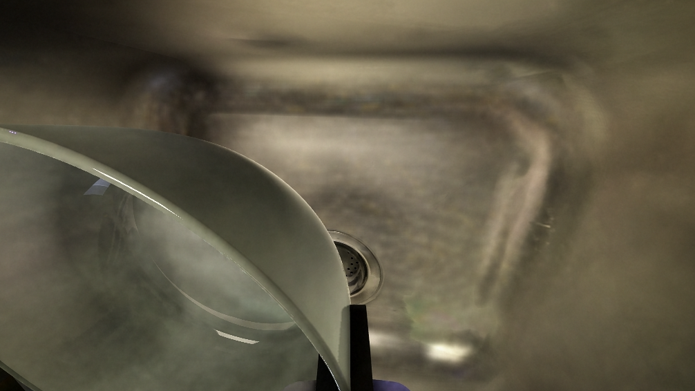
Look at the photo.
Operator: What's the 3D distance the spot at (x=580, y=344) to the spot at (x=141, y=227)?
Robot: The distance from the spot at (x=580, y=344) to the spot at (x=141, y=227) is 30.2 cm.
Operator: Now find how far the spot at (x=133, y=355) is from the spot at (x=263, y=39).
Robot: A straight line from the spot at (x=263, y=39) to the spot at (x=133, y=355) would be 20.7 cm long.
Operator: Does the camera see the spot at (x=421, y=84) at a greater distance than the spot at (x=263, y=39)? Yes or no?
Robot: yes
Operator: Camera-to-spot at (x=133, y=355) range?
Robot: The spot at (x=133, y=355) lies at roughly 14.4 cm from the camera.
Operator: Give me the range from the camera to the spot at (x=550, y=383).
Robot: In camera coordinates, the spot at (x=550, y=383) has a depth of 18.3 cm.
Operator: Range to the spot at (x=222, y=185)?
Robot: The distance between the camera and the spot at (x=222, y=185) comes out to 6.3 cm.
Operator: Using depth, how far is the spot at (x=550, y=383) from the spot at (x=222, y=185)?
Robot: Going straight from the spot at (x=550, y=383) to the spot at (x=222, y=185) covers 27.4 cm.
